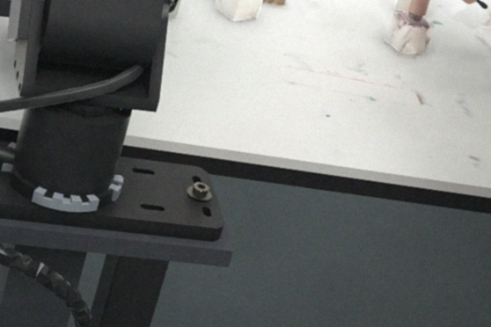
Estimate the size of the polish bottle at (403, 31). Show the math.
True span ≈ 3.7 cm
Opposite edges: (388, 27), (429, 40)
Apparent span = √((429 - 388)² + (40 - 27)²) = 43 px
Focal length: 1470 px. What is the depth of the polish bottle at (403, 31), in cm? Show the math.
Depth = focal length × true span / apparent span = 1470 × 3.7 / 43 = 126.5 cm
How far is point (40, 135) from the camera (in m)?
0.849
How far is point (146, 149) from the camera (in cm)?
102.0
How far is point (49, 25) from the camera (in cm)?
82.8
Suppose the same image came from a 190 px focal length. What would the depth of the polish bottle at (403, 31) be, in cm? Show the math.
Depth = focal length × true span / apparent span = 190 × 3.7 / 43 = 16.3 cm
